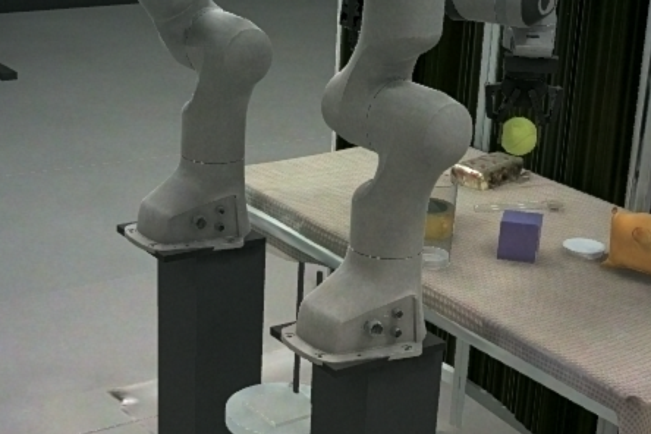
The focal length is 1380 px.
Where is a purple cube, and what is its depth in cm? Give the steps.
Location: (519, 247)
Edges: (516, 260), (522, 211)
Size in the image = √((522 − 516)² + (260 − 211)²) = 49 px
Actual size ≈ 9.2 cm
Depth = focal length × actual size ÷ size in the image = 1380 × 9.2 ÷ 49 = 259.1 cm
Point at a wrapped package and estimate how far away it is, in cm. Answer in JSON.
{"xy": [488, 169], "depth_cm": 277.3}
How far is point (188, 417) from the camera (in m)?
2.512
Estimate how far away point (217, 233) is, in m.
2.377
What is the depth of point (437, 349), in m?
2.056
